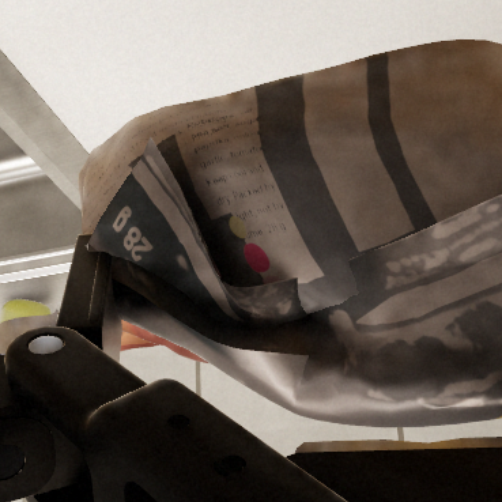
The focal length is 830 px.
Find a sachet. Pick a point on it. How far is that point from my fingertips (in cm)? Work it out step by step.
Where the fingertips would meet: at (316, 248), depth ≈ 16.9 cm
Sachet: at (431, 176), depth ≈ 12.8 cm
Ahead = object depth - fingertip depth = 12.8 - 16.9 = -4.1 cm
Right of the fingertips ≈ 0.9 cm
Down from the fingertips ≈ -1.2 cm
Distance = sqrt(ahead^2 + right^2 + down^2) = sqrt((-4.1)^2 + 0.9^2 + (-1.2)^2) = 4.4 cm
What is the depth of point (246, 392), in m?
0.87
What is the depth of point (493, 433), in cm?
76.2
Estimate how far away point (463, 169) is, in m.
0.12
